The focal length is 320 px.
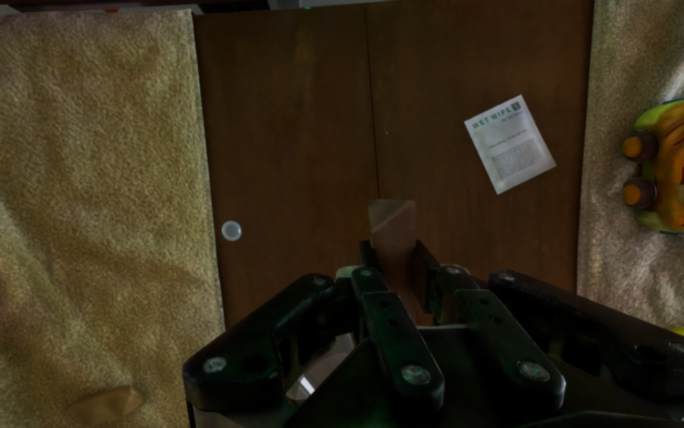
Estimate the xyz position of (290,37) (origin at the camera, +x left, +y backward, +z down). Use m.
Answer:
(0.049, -0.305, -0.169)

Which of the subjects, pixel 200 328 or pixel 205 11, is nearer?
pixel 200 328

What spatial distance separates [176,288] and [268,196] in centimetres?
12.7

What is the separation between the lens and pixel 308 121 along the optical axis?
31.1 centimetres

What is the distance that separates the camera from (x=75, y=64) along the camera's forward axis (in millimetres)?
294

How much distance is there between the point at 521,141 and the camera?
31.4cm

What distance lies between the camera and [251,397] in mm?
71

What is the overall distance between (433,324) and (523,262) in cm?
24.5

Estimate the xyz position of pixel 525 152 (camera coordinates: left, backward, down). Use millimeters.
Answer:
(-181, -315, -60)

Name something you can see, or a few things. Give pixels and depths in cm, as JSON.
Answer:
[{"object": "small white printed packet", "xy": [510, 140], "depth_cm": 31.3}]

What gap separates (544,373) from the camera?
6.7cm

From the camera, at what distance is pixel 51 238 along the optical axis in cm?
30.4

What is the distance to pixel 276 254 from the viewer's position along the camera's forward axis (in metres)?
0.318

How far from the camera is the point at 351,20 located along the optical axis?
30.6cm

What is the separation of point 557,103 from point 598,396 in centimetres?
32.8

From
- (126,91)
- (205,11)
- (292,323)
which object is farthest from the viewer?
(205,11)

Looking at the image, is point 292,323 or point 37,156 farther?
point 37,156

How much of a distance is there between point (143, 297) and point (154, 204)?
92mm
